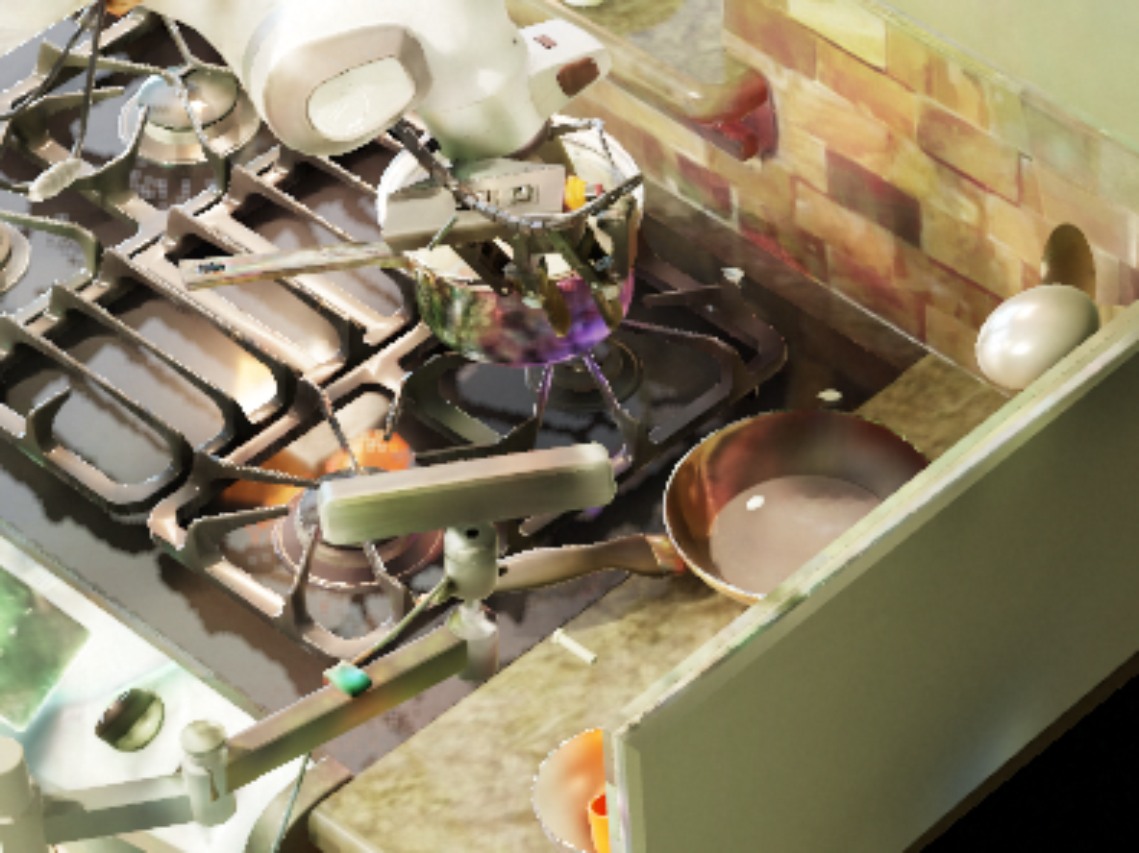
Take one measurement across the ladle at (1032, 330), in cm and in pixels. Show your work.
Physical size: about 8.5 cm
Endpoints: (983, 370), (1083, 291)
Size in the image = sqrt((1083 - 983)^2 + (370 - 291)^2) = 127 px
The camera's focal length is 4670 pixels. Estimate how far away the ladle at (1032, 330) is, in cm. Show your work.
Depth = focal length * physical size / size in the image = 4670 * 8.5 / 127 = 312.6 cm
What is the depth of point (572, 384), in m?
3.47
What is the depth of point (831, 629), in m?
2.94
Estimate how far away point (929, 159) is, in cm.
338.9
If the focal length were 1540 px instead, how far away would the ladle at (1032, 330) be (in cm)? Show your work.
Depth = focal length * physical size / size in the image = 1540 * 8.5 / 127 = 103.1 cm
